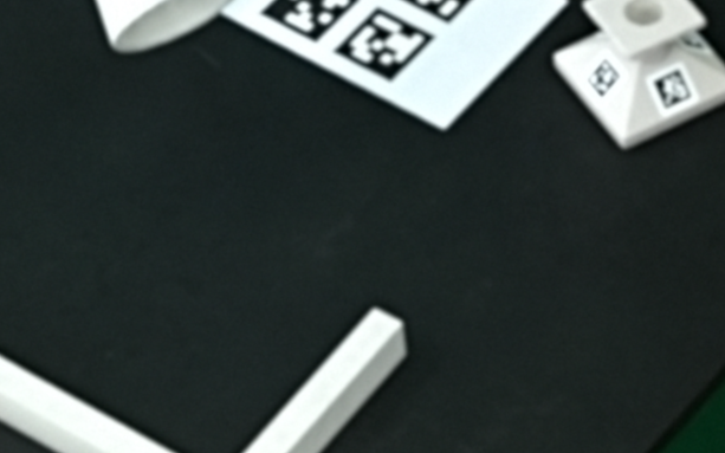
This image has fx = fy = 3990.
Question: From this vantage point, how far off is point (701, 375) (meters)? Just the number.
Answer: 2.33

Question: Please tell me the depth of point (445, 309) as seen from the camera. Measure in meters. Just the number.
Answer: 2.38

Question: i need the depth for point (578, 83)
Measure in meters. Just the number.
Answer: 2.47

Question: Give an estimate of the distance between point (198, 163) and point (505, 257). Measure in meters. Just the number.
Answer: 0.21

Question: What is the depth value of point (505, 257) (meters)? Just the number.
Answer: 2.40

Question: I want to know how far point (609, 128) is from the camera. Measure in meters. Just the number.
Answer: 2.46

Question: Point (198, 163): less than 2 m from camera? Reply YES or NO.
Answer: NO

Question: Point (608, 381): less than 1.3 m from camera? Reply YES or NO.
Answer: NO

